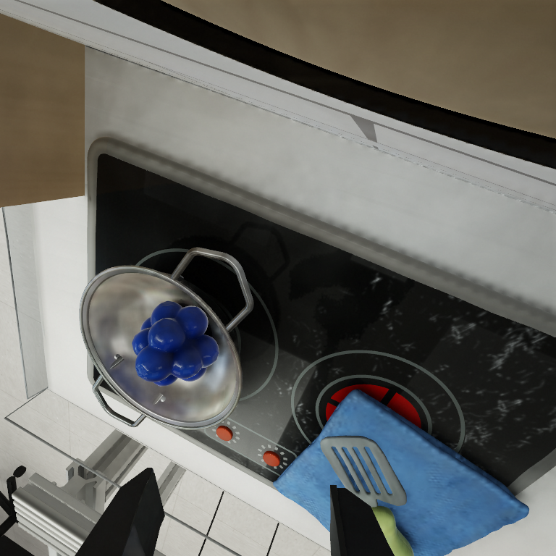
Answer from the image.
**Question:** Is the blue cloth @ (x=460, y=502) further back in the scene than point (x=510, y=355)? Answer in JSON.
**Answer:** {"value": true}

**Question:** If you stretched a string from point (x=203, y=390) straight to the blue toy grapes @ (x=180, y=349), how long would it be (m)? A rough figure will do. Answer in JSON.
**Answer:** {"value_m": 0.04}

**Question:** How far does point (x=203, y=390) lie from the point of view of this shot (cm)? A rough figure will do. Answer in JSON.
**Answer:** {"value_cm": 18}

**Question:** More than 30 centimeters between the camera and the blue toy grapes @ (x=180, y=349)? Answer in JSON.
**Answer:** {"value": false}

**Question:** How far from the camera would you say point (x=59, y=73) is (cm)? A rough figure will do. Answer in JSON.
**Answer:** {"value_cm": 13}

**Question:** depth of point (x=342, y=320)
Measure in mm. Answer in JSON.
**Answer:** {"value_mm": 145}

